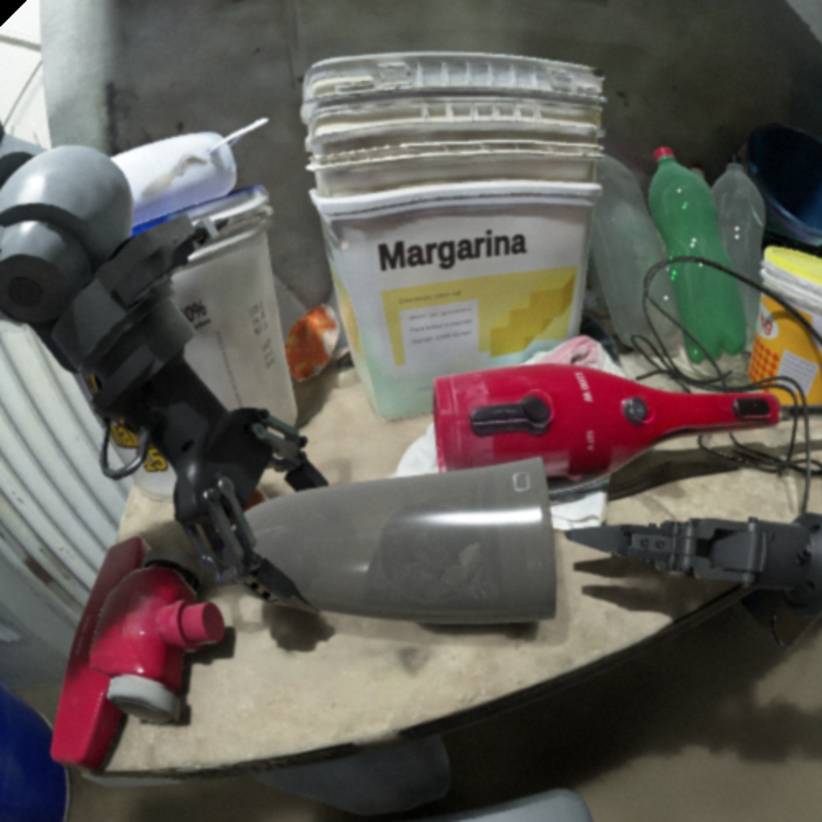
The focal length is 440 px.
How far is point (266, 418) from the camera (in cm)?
27.3
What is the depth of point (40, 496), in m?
0.742
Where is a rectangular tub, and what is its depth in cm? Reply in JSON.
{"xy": [476, 68], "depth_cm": 27.0}
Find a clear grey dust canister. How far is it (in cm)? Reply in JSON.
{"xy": [335, 548], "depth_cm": 25.1}
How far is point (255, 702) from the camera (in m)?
0.256
